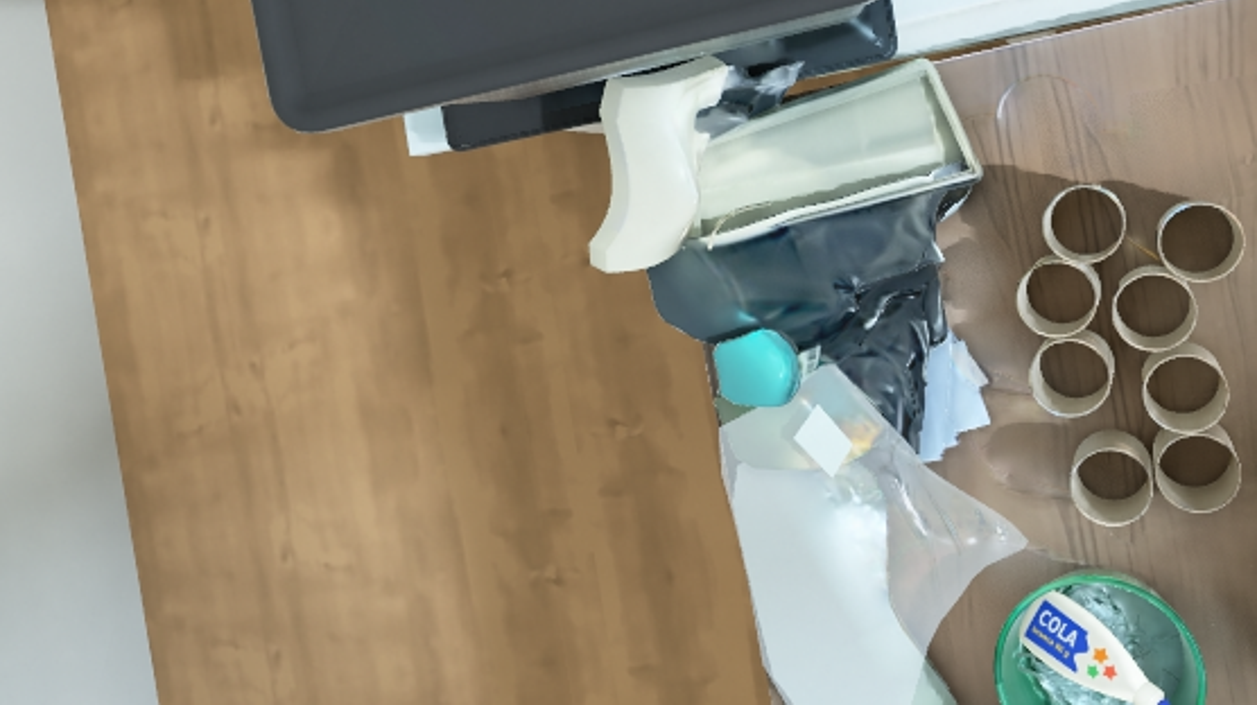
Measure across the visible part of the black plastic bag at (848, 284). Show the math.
Physical size ~ 22.8 cm
Edges: (683, 245), (944, 308)
Apparent size = sqrt((944 - 683)**2 + (308 - 245)**2) = 268 px
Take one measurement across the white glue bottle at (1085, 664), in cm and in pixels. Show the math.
Physical size ~ 5.1 cm
Edges: (1073, 682), (1110, 633)
Apparent size = sqrt((1110 - 1073)**2 + (682 - 633)**2) = 61 px
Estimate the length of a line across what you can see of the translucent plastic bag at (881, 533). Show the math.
Physical size ~ 21.6 cm
Edges: (744, 563), (992, 509)
Apparent size = sqrt((992 - 744)**2 + (563 - 509)**2) = 254 px
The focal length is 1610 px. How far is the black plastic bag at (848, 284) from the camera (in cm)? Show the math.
Distance from the camera = focal length * physical size / apparent size = 1610 * 22.8 / 268 = 137.0 cm
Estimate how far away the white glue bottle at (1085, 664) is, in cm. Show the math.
Distance from the camera = focal length * physical size / apparent size = 1610 * 5.1 / 61 = 134.6 cm
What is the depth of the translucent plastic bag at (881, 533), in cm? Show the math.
Distance from the camera = focal length * physical size / apparent size = 1610 * 21.6 / 254 = 136.9 cm
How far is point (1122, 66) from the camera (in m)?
1.325
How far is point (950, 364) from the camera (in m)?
1.378
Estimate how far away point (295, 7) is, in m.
1.182
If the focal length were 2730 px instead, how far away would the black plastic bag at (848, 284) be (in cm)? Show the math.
Distance from the camera = focal length * physical size / apparent size = 2730 * 22.8 / 268 = 232.3 cm
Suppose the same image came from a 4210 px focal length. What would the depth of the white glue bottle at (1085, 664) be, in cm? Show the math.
Distance from the camera = focal length * physical size / apparent size = 4210 * 5.1 / 61 = 352.0 cm
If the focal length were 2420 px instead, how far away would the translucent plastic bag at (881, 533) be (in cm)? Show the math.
Distance from the camera = focal length * physical size / apparent size = 2420 * 21.6 / 254 = 205.8 cm
